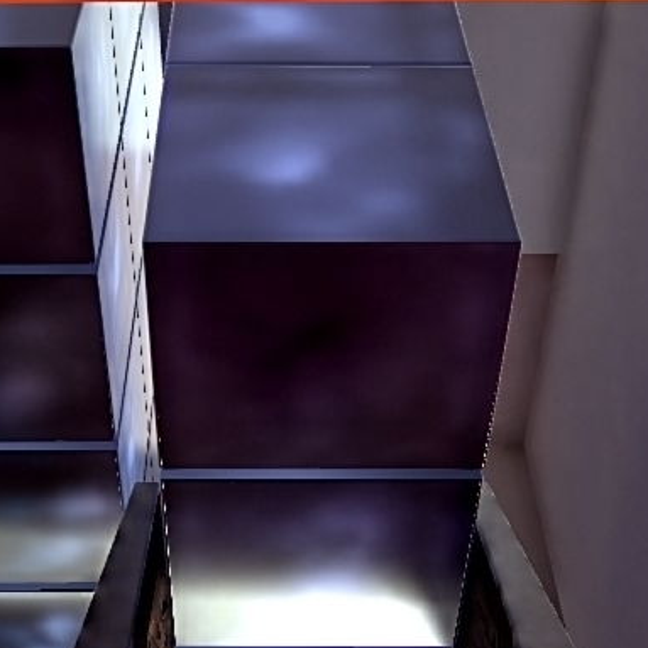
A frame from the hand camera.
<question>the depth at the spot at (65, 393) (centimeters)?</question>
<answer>~20.8 cm</answer>
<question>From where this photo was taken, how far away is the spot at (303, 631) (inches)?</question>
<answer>~7.2 in</answer>
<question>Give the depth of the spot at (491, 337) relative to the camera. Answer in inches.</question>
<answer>~5.9 in</answer>
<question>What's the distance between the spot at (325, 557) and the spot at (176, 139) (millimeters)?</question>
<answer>~61 mm</answer>
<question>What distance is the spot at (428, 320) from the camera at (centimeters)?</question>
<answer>~14.8 cm</answer>
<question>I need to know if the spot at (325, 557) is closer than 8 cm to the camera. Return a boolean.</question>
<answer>False</answer>
